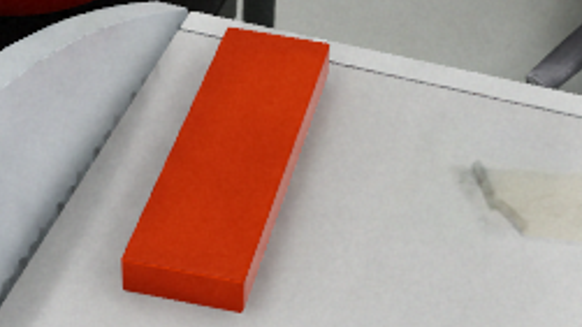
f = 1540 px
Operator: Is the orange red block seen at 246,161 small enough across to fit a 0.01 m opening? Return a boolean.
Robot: false
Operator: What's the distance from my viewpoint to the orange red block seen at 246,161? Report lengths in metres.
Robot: 0.378 m
